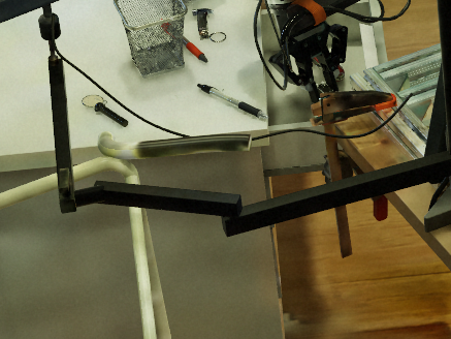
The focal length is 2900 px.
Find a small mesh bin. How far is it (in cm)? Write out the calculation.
Pixel: (160, 53)
Opposite edges: (128, 39), (184, 19)
Span in the image = √((184 - 128)² + (39 - 19)²) = 59 px
Real span ≈ 9.2 cm
Distance from the camera = focal length · real span / span in the image = 2900 · 9.2 / 59 = 452.2 cm
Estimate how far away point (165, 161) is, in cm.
442.4
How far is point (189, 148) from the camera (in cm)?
379.3
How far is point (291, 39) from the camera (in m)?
4.480
